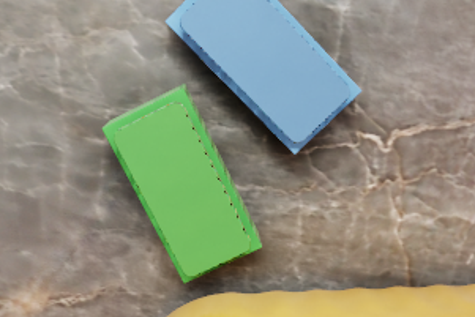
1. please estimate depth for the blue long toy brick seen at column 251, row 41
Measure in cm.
About 22.0cm.
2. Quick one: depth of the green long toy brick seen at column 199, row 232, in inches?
Around 9.2in.
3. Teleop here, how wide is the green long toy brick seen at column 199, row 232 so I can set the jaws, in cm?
Best guess: 3.3cm.
